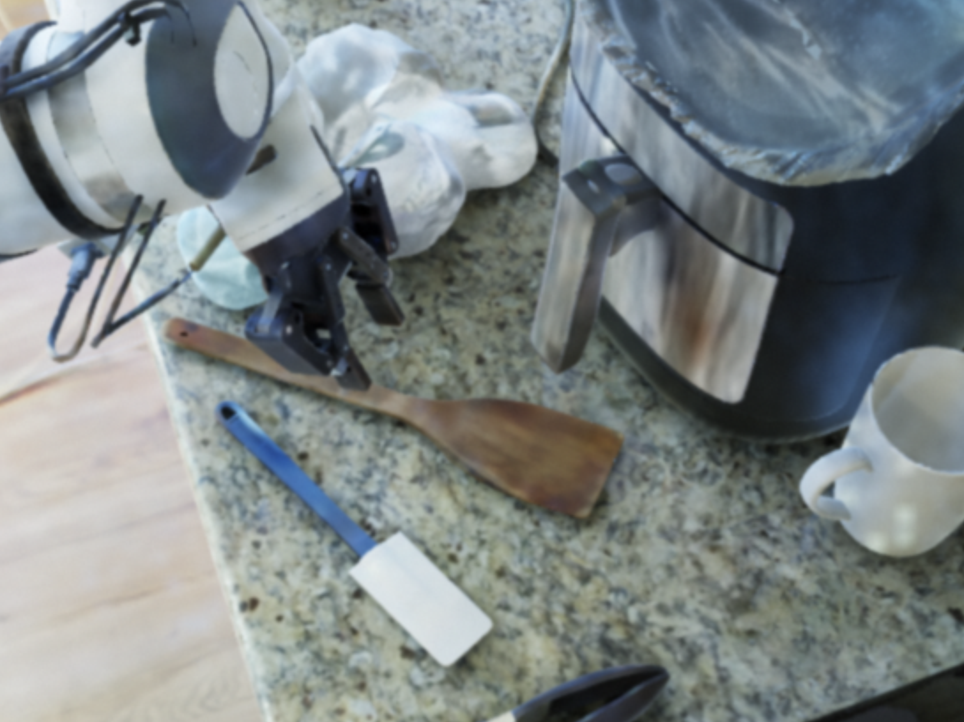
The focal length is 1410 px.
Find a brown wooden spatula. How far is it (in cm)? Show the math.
Position in the image: (540, 457)
Endpoints: (161, 328), (606, 477)
Size in pixels = √((606 − 161)² + (477 − 328)²) = 469 px
Real size ≈ 32.3 cm
Distance from the camera = focal length × real size ÷ size in pixels = 1410 × 32.3 ÷ 469 = 97.1 cm
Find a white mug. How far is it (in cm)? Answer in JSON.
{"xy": [917, 404], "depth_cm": 89.2}
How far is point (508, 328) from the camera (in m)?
0.99
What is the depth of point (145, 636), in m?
1.78
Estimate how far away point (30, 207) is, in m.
0.64
